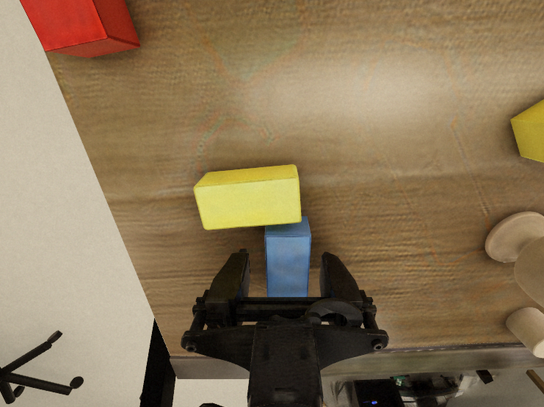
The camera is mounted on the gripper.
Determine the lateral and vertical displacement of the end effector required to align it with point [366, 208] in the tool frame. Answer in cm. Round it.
You'd move 6 cm right and 3 cm up.
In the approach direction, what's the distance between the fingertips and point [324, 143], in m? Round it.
0.02 m forward.
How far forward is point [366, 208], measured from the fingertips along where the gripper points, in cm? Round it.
About 2 cm along the axis.
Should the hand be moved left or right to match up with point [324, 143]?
Right!
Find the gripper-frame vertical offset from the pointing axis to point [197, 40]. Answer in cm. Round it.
You'd move 13 cm up.
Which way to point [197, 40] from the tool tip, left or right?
Left, no doubt.
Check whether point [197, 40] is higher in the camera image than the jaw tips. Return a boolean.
True.
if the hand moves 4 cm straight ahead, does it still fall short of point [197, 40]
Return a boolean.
False
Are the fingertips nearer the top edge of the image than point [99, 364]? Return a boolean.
True.
